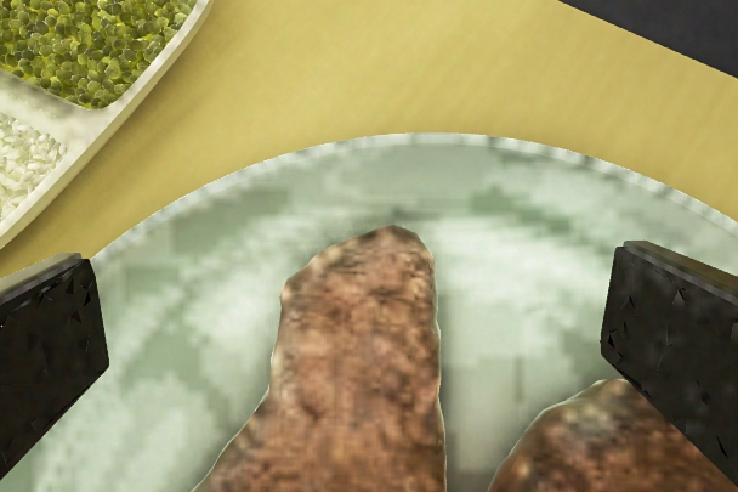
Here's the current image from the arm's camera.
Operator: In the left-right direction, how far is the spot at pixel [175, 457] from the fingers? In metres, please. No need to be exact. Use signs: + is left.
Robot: 0.04
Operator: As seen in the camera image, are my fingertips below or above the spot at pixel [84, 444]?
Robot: above
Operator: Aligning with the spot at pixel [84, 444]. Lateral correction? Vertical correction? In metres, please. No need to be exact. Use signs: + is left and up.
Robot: (0.06, -0.04)
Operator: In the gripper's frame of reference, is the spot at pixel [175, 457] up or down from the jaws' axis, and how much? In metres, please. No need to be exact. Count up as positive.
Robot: -0.05
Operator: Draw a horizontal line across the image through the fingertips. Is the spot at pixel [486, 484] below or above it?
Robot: below
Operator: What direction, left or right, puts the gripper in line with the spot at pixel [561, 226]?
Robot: right
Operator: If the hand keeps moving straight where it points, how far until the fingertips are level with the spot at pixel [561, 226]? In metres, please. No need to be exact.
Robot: 0.04
